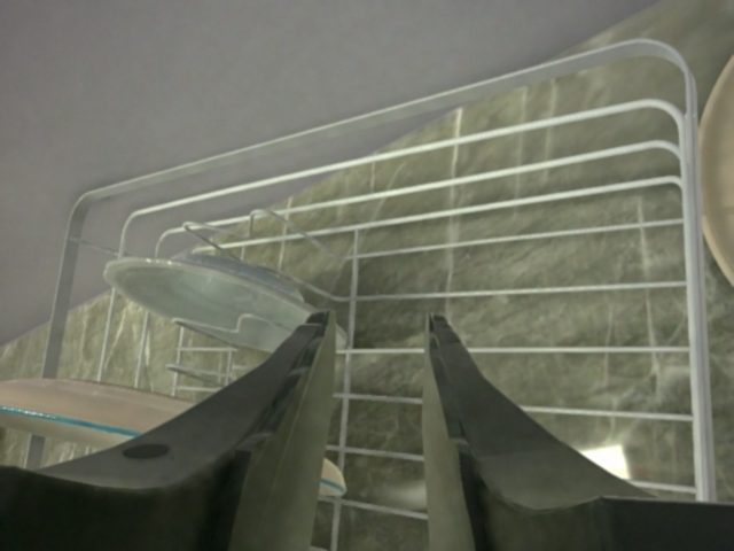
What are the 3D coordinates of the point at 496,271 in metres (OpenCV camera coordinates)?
(0.075, -0.002, 0.364)

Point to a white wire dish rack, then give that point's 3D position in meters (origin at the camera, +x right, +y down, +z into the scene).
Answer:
(699, 280), at (0.102, 0.002, 0.191)

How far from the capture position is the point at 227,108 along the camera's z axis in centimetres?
37.9

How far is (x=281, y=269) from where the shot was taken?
0.472 m

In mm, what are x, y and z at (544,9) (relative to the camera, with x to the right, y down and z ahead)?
(95, -142, 334)

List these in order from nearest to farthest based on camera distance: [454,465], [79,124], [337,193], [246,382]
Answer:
[454,465] < [246,382] < [79,124] < [337,193]

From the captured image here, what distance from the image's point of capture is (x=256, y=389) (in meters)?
0.098

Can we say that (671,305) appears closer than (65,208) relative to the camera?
Yes

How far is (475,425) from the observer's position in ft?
0.288

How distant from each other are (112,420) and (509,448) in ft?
0.671

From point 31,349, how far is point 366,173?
461 mm

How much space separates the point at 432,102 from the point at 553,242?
119mm

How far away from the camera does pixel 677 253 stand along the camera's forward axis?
1.006ft

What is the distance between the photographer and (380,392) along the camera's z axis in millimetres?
394

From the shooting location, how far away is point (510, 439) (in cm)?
8.3

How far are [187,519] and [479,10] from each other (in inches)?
12.71

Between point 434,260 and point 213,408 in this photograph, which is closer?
point 213,408

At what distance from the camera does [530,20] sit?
0.340 metres
